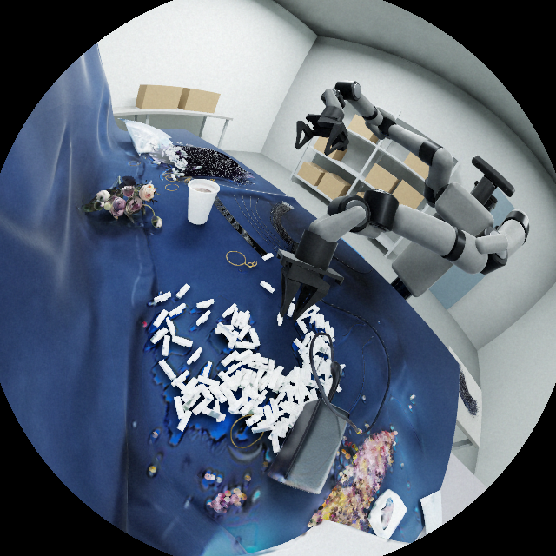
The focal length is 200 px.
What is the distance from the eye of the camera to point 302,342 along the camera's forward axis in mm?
342

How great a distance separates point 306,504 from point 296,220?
693mm

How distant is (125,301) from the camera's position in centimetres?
24.4

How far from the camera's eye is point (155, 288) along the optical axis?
0.296m

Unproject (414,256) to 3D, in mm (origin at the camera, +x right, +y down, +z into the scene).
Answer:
(484, -75, 610)

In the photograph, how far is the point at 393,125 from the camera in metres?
0.515

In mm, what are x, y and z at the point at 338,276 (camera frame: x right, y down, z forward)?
(91, -2, 299)

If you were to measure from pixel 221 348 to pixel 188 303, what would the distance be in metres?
0.092

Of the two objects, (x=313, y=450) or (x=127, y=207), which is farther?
(x=127, y=207)

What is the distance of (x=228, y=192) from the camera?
23.24 inches

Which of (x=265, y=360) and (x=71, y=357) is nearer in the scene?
(x=71, y=357)

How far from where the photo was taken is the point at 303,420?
0.223 meters

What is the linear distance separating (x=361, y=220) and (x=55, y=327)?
359mm

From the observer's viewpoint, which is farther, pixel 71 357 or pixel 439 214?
pixel 439 214

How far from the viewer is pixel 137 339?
23.1cm

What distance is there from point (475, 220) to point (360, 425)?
62.6cm

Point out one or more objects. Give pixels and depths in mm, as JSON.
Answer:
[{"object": "artificial flower bouquet", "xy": [130, 188], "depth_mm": 315}, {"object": "dark grey power adapter", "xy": [308, 470], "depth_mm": 160}, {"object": "white paper cup", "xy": [204, 199], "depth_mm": 388}]

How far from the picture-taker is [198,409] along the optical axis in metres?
0.205
